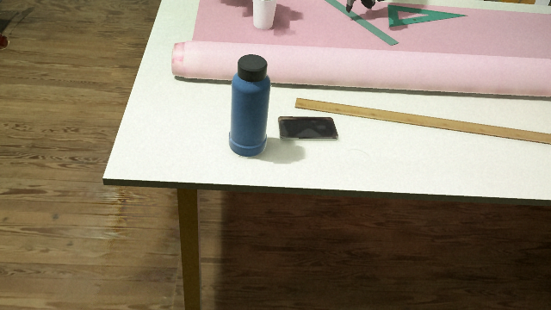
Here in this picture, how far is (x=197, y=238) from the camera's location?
1.534m

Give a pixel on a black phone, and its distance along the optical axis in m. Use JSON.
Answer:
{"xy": [303, 126], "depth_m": 1.336}

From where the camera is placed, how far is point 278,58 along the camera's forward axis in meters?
1.437

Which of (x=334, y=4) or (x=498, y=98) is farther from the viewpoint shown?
(x=334, y=4)

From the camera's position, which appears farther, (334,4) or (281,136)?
(334,4)

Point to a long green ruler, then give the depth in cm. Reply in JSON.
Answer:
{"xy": [355, 17], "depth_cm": 182.9}

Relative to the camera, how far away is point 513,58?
4.963ft

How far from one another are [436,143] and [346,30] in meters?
0.603

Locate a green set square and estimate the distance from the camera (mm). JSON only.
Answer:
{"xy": [439, 16], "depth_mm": 1895}

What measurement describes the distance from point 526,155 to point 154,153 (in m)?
0.971

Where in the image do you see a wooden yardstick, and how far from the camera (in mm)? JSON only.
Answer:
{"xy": [323, 108], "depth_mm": 1410}

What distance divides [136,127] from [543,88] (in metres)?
1.188

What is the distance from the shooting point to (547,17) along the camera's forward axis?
1.979 m

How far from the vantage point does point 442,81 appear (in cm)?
148.0

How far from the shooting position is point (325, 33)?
5.679 feet

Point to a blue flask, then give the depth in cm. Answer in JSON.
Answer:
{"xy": [250, 125], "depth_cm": 117.4}

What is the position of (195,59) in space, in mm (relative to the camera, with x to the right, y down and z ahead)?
(-224, -268, 1419)

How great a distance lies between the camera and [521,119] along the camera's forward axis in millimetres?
1463

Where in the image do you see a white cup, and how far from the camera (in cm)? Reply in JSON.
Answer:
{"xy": [266, 11], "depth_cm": 165.7}

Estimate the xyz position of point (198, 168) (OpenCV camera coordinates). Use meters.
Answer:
(-0.184, 0.032, 1.200)

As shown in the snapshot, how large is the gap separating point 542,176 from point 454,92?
0.375 meters

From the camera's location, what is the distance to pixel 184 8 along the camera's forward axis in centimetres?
178.2

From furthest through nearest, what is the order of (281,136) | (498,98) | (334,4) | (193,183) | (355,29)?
(334,4) → (355,29) → (498,98) → (281,136) → (193,183)
